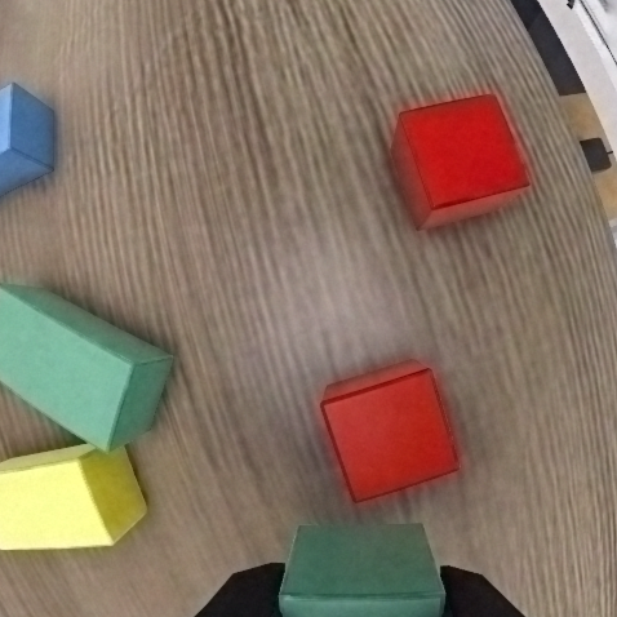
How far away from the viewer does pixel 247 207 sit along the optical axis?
0.459ft

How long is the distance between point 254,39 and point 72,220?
9.4 centimetres

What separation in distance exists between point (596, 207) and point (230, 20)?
0.153 metres

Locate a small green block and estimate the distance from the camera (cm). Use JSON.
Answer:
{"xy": [345, 595], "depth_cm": 6.6}

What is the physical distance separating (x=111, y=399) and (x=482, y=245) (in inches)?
4.74

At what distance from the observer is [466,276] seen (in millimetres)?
133

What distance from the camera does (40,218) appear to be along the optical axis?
0.148 m

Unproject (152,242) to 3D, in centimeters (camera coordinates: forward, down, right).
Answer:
(14.3, -2.2, -5.3)

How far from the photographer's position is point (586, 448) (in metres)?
0.127

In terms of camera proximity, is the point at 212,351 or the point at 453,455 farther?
the point at 212,351

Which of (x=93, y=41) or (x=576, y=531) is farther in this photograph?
(x=93, y=41)

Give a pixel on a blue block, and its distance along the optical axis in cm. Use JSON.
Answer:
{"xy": [13, 141], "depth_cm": 12.1}

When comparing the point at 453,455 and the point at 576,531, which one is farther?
the point at 576,531

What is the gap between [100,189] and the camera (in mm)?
145

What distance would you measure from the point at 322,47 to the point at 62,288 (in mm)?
128

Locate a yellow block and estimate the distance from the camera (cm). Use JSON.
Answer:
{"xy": [74, 496], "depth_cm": 11.4}

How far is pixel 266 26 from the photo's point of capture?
14.1 cm

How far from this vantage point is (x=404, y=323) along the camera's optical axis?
0.440 feet

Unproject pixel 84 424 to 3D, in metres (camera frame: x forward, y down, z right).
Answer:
(0.112, 0.033, -0.065)

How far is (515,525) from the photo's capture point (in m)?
0.129
